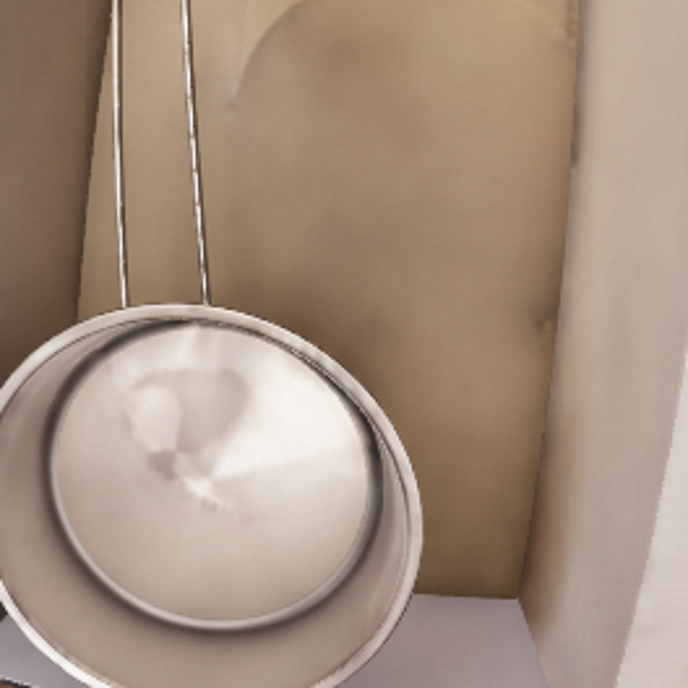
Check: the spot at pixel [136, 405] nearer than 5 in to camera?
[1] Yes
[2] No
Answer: [2]
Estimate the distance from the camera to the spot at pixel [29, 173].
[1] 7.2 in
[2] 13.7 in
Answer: [1]
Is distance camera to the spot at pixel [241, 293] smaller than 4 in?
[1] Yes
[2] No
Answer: [2]
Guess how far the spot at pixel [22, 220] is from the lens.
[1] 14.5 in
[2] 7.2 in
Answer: [2]
